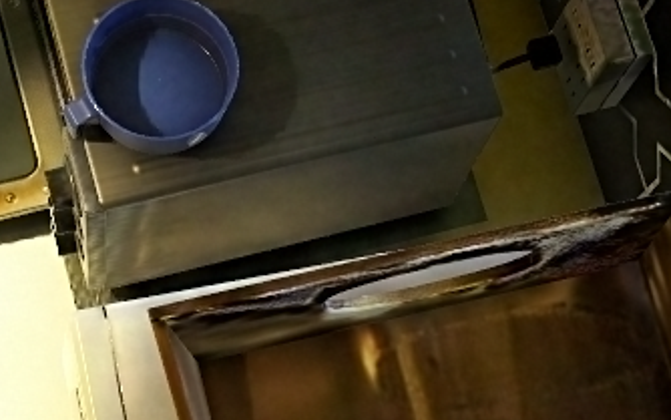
depth at the blue cup at <145, 51>:
1.34 m
estimated depth of the surface at <591, 199>:
1.64 m
shallower of the surface at <374, 23> and the surface at <163, 346>:
the surface at <163, 346>
